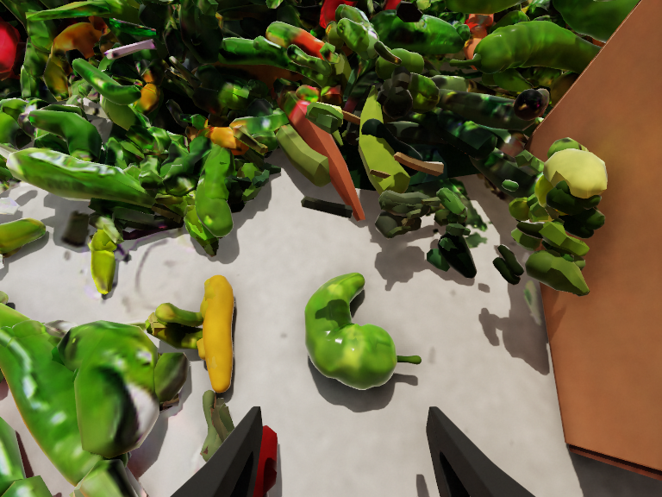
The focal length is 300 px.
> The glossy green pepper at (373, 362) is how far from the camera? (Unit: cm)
approximately 14.6 centimeters
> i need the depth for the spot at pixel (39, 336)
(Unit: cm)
approximately 16.4 centimeters
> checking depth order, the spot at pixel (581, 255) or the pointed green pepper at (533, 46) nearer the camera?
the spot at pixel (581, 255)
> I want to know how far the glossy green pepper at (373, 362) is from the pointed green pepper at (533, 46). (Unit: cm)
approximately 23.5 centimeters
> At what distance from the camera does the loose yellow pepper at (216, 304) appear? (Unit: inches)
approximately 6.9 inches
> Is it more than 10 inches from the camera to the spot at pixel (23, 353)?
nope
